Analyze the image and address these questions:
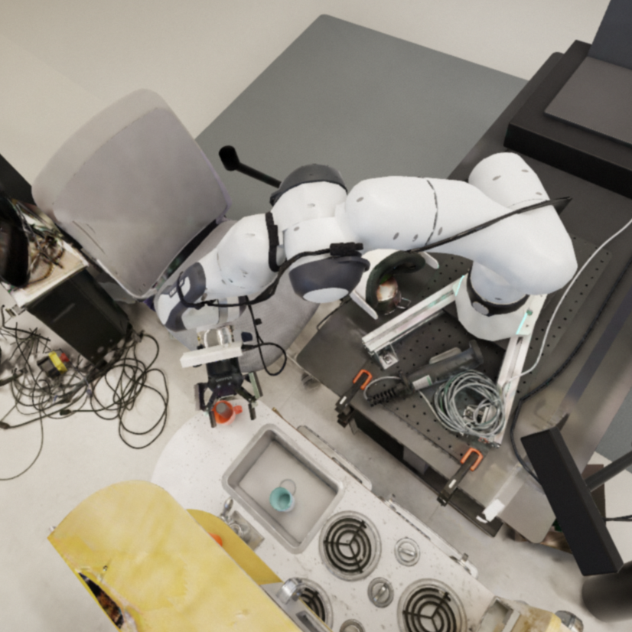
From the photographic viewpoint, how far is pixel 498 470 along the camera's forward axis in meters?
1.050

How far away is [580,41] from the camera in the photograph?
1394 millimetres

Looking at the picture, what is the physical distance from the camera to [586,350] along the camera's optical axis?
3.691ft

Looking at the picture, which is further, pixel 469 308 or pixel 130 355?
pixel 130 355

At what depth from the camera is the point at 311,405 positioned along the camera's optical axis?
6.181 feet

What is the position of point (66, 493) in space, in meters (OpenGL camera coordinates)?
(-0.884, -0.622, -1.879)

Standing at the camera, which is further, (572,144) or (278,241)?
(572,144)

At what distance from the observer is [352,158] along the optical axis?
2.327 m

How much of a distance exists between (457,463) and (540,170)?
2.566 feet

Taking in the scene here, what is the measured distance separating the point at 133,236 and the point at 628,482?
165.1 cm

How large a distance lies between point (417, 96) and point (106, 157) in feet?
5.377

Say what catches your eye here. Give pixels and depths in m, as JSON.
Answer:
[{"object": "chair", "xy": [125, 175], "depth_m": 1.383}, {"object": "microwave door", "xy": [291, 606], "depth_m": 0.830}, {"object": "sink basin", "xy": [288, 459], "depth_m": 1.328}, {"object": "black tube", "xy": [617, 598], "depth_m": 1.352}]

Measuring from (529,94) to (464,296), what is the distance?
0.759 meters

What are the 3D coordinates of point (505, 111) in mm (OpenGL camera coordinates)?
(534, 581, -1439)

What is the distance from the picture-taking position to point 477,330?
3.620ft

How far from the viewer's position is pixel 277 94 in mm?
2574

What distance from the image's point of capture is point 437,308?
1.156 meters

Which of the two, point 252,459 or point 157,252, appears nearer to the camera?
point 252,459
